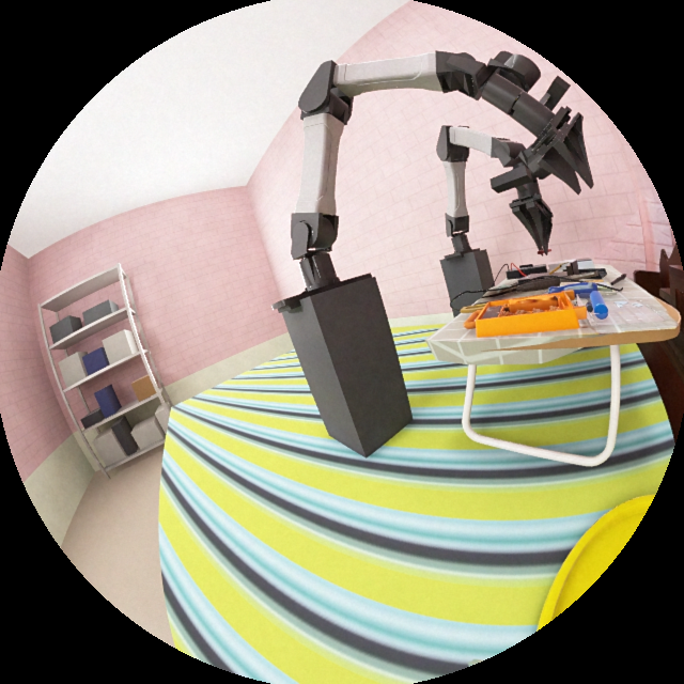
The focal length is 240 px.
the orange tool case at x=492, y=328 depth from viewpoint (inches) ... 9.0
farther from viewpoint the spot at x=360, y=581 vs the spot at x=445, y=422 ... spot at x=445, y=422
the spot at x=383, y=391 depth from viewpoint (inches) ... 17.2
